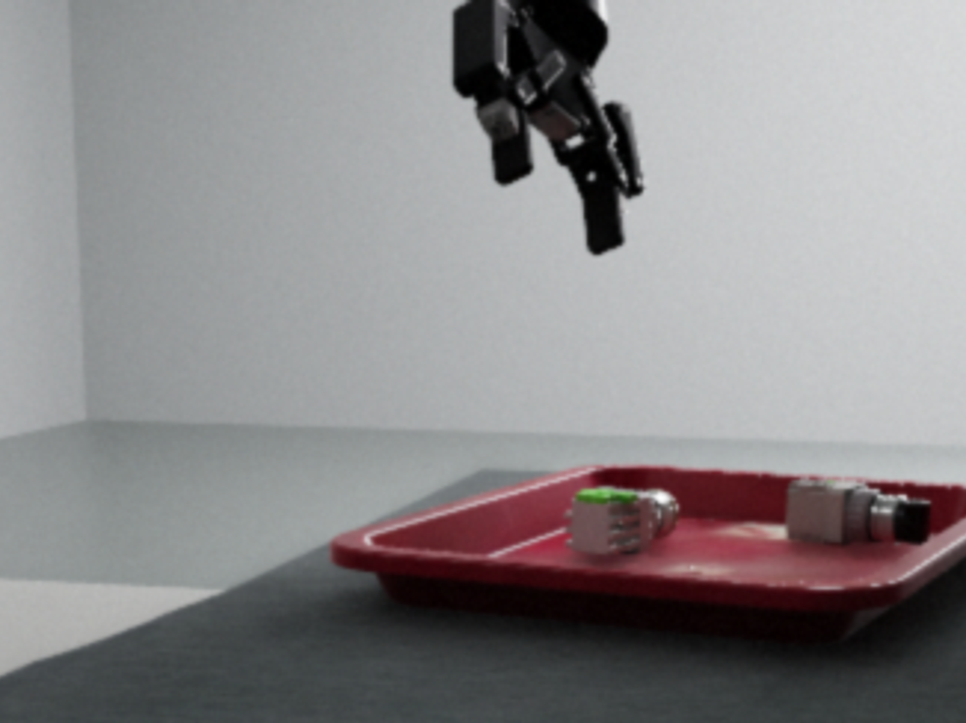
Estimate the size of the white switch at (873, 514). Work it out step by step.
True span ≈ 7.4 cm
Endpoints: (785, 514), (929, 514)
Apparent span = 929 − 785 = 144 px
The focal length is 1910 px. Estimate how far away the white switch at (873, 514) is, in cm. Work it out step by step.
Depth = focal length × true span ÷ apparent span = 1910 × 7.4 ÷ 144 = 98.2 cm
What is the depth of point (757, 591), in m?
0.73
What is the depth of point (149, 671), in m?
0.71
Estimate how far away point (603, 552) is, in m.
0.92
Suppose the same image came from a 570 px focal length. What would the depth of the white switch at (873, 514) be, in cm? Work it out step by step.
Depth = focal length × true span ÷ apparent span = 570 × 7.4 ÷ 144 = 29.3 cm
